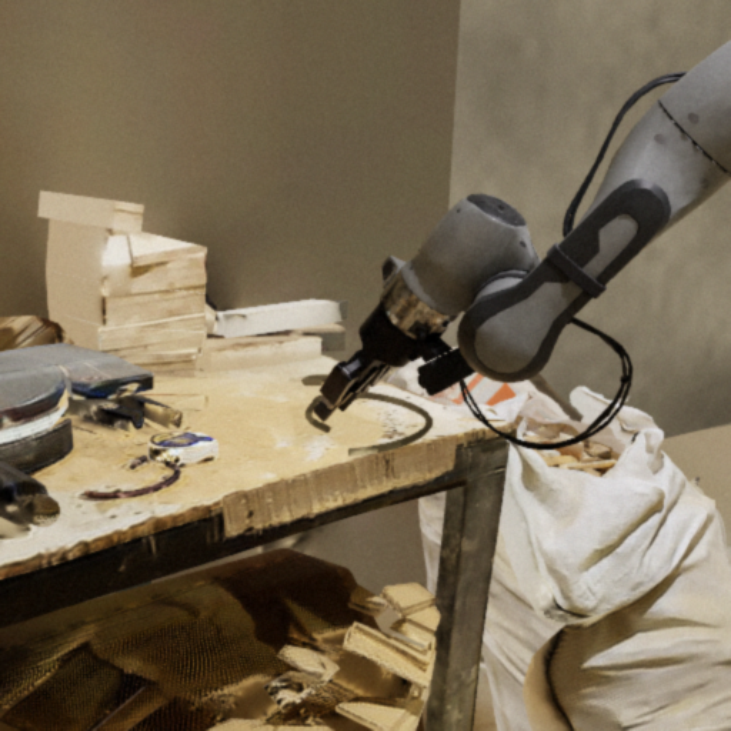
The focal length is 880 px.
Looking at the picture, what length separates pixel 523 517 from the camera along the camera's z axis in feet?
4.044

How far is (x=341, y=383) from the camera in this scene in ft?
3.452

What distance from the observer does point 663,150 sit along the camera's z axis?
0.852m

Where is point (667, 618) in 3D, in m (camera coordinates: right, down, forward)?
(0.466, 0.391, 1.361)

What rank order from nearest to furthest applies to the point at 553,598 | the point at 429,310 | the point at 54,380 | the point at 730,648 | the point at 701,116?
the point at 701,116
the point at 429,310
the point at 54,380
the point at 553,598
the point at 730,648

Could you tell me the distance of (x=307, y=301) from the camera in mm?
1615

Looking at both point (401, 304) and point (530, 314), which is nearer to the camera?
point (530, 314)

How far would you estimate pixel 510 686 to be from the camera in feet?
4.750

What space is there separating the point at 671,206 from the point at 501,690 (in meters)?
0.946

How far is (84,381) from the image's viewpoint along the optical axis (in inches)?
42.68

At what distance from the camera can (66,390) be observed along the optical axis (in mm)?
1068

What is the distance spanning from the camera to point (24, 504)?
825 mm

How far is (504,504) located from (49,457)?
0.623 m

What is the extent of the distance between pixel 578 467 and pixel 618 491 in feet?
0.510

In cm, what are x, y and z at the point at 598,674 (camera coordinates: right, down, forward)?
(35.0, 46.4, 132.3)

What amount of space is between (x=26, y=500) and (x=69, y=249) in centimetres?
55.8

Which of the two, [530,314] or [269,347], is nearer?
[530,314]
